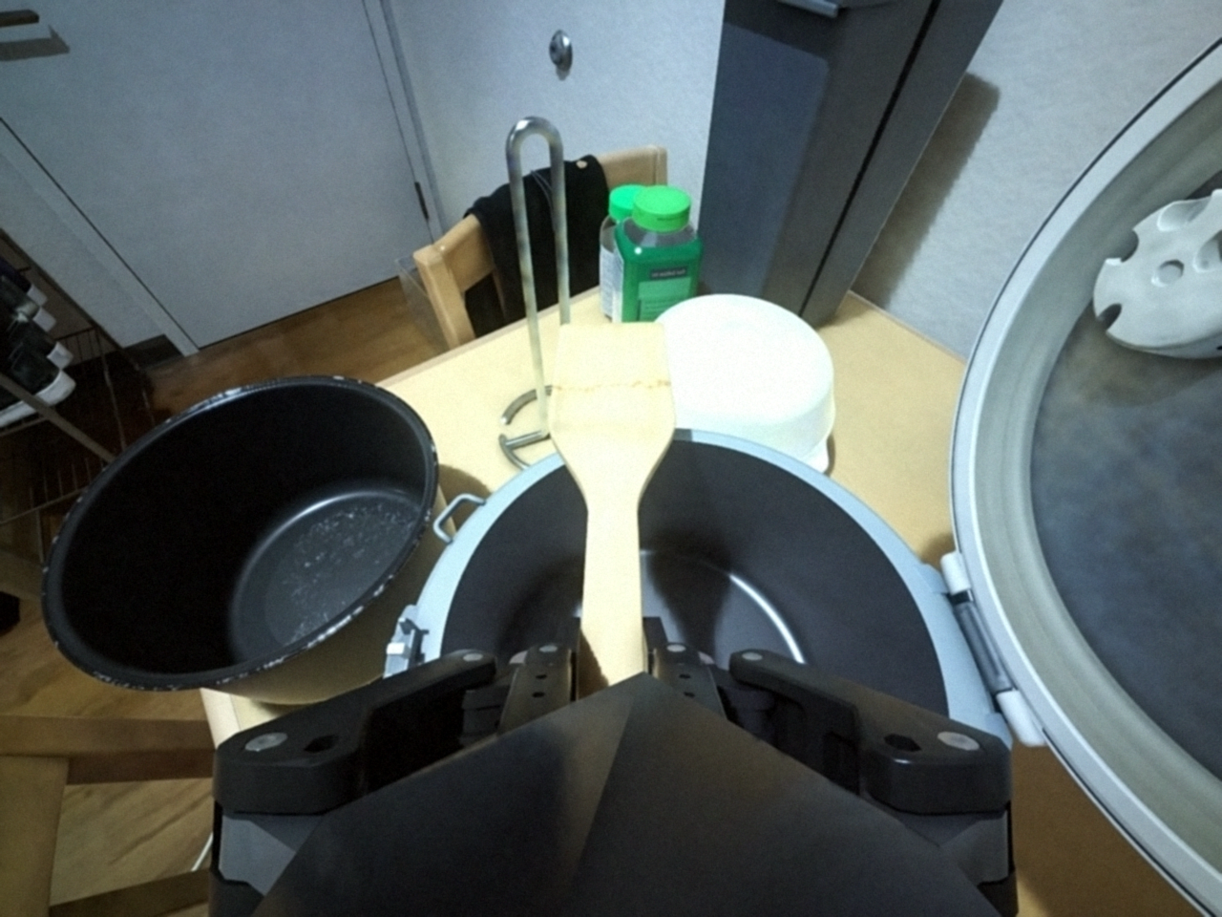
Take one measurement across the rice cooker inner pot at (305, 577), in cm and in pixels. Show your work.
True span ≈ 23.1 cm
Edges: (231, 694), (262, 382)
Apparent span = sqrt((262 - 231)^2 + (694 - 382)^2) = 314 px
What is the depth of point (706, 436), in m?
0.290
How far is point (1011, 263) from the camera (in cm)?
57.6
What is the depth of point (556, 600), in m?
0.369
